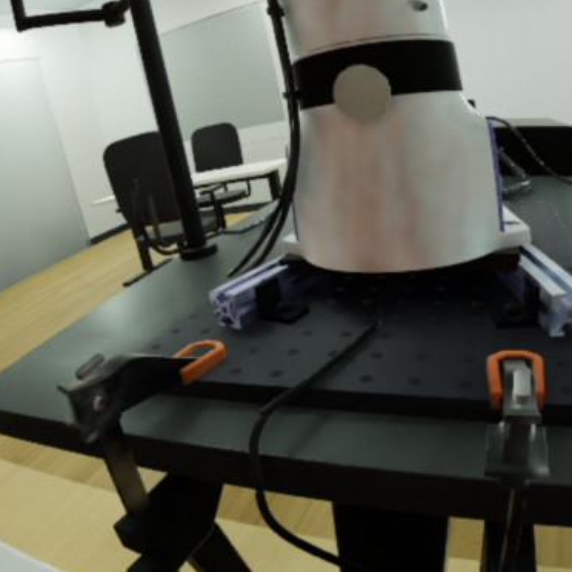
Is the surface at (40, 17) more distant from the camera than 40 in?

no

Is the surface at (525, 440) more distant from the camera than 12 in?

no

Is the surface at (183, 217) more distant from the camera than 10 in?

yes

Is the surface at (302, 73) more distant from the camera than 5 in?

yes

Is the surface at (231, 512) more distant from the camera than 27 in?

yes

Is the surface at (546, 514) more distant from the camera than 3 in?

yes

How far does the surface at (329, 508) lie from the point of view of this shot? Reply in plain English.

Roughly 50.7 in from the viewpoint.

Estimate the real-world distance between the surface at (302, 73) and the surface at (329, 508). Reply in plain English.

Somewhere around 48.7 in.

